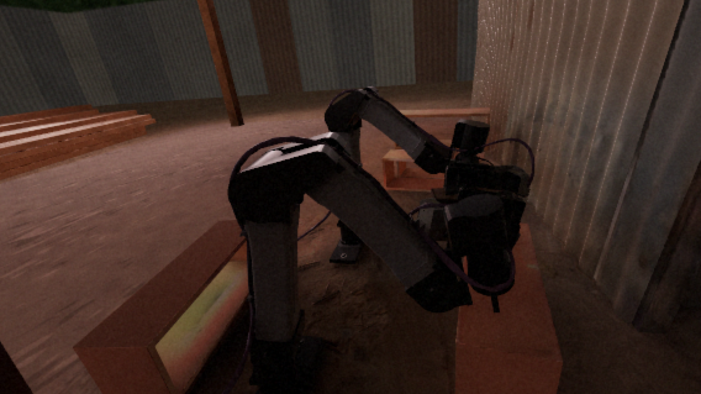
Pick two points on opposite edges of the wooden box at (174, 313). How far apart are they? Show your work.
True size ≈ 17.5 cm
Endpoints: (147, 282), (209, 354)
Apparent size = √((209 - 147)² + (354 - 282)²) = 95 px
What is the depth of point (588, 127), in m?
0.755
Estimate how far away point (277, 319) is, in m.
0.427
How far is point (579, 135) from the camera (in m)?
0.779
